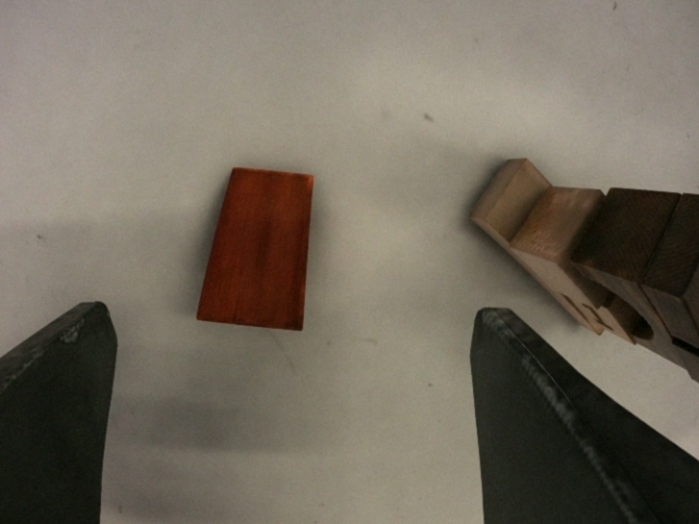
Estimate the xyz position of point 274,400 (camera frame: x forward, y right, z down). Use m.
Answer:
(0.150, -0.032, 0.059)

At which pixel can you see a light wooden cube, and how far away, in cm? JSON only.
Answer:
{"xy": [555, 244], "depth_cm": 10.9}

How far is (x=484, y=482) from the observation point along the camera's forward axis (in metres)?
0.061

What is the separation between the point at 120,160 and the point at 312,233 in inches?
3.17

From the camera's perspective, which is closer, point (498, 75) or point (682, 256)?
point (682, 256)

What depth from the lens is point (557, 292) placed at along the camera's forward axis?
14.5cm

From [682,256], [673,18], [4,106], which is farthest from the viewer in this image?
[673,18]

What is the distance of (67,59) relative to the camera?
4.29 inches

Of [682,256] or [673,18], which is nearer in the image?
[682,256]

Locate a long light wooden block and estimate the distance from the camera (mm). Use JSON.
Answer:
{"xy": [526, 179], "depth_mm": 129}

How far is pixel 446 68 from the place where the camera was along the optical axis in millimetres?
132

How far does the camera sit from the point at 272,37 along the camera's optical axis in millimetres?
121

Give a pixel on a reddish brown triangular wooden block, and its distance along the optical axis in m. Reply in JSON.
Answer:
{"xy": [263, 280], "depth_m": 0.106}

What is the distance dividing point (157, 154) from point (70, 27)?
0.076 metres

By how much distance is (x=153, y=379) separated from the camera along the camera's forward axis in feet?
0.464

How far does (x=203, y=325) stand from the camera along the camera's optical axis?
0.458 ft

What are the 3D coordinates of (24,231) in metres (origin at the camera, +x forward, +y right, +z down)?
(0.120, -0.141, -0.013)

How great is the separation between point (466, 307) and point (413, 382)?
4.0 cm

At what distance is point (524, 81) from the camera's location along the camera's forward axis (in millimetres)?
137

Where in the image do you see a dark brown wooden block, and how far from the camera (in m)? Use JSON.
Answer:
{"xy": [611, 237], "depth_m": 0.091}

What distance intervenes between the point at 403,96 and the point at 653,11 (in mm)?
183
